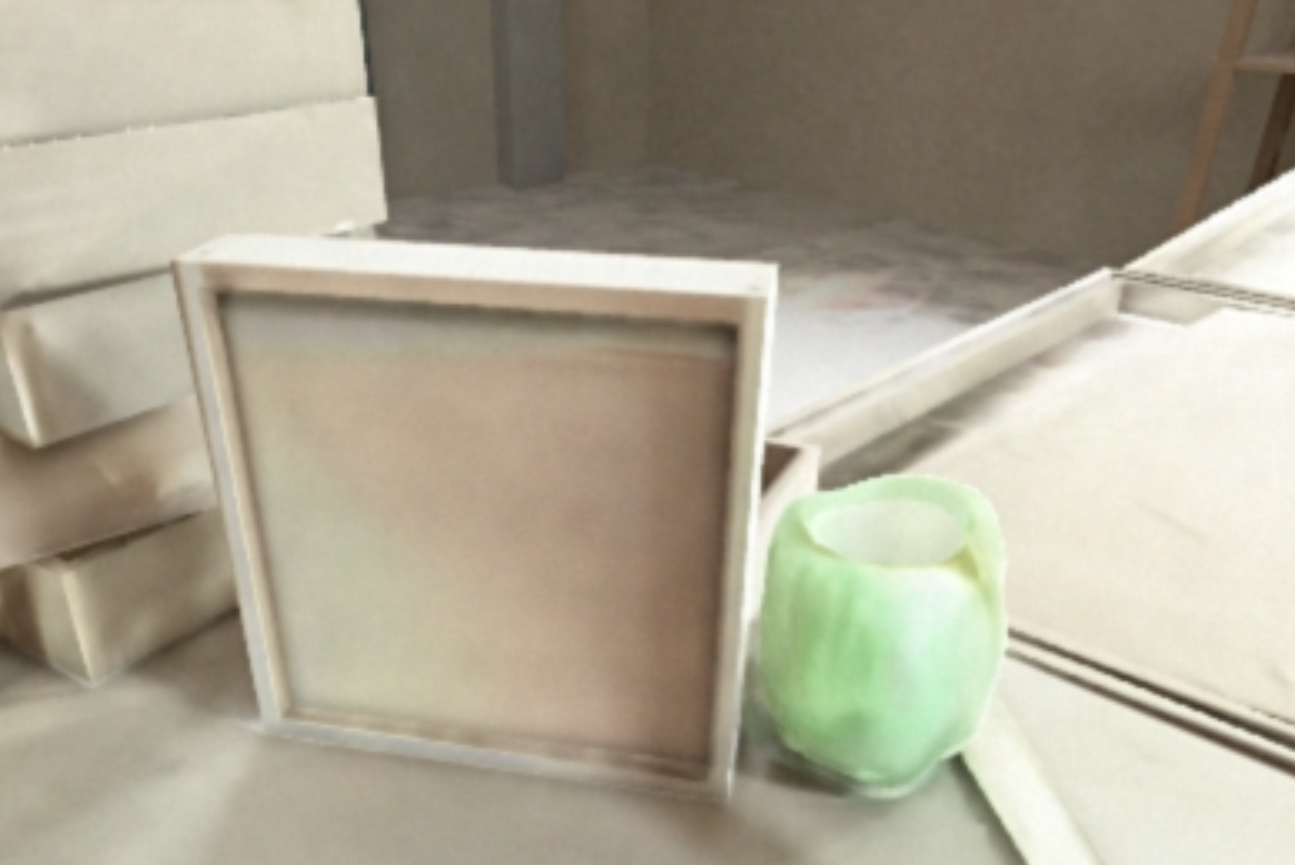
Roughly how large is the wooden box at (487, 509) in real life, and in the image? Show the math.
Actual size ~ 20.2 cm
Edge pixels: (213, 486), (753, 532)
Size in the image = sqrt((753 - 213)**2 + (532 - 486)**2) = 542 px
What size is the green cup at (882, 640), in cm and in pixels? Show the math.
Actual size ~ 12.3 cm
Edge pixels: (882, 478), (882, 787)
Size in the image = 787 - 478 = 309 px
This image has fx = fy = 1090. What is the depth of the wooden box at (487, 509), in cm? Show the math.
Depth = focal length * actual size / size in the image = 1090 * 20.2 / 542 = 40.6 cm
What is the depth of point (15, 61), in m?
0.401
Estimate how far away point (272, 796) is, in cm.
43.9
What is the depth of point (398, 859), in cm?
41.0
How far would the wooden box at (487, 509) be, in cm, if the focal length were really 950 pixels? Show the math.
Depth = focal length * actual size / size in the image = 950 * 20.2 / 542 = 35.4 cm
